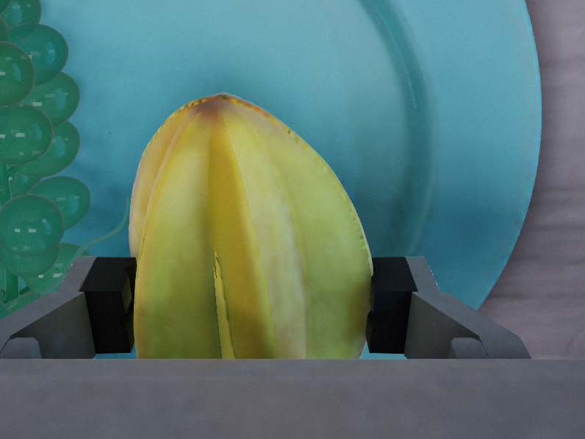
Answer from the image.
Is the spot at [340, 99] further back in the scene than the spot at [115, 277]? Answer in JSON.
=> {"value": true}
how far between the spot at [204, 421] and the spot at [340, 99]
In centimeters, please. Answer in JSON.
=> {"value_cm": 12.1}
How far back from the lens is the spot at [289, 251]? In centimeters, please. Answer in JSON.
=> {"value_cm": 11.5}
